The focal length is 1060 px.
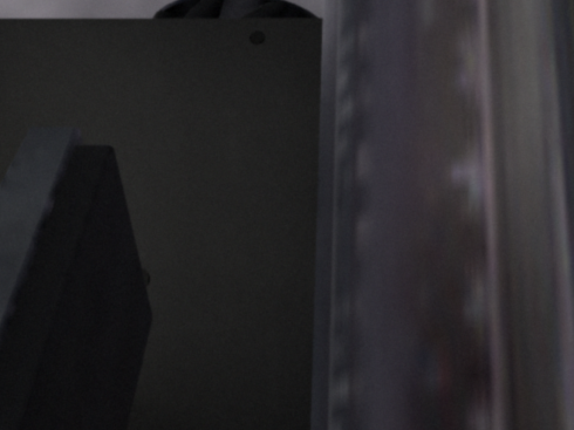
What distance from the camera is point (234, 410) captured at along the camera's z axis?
613 millimetres

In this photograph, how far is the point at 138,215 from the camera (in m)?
0.660

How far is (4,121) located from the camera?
69.1cm

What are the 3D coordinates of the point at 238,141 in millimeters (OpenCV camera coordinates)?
(-30, -47, 670)

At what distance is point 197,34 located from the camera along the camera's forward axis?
69.9 cm

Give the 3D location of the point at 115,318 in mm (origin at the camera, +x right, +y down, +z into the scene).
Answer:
(-14, 9, 93)

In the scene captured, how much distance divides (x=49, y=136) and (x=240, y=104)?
59.1 cm

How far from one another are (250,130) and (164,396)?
0.171 m

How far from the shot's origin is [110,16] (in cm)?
102.1

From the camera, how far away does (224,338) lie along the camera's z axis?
2.059 feet

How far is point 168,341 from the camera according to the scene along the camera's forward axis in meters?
0.630

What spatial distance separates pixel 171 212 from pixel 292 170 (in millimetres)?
78

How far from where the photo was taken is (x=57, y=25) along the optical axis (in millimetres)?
712

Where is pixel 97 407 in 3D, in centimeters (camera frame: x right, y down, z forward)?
(-1.5, 1.5, 8.8)

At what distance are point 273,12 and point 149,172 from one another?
212mm

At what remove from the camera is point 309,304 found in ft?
2.063

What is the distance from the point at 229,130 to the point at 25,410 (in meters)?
0.605
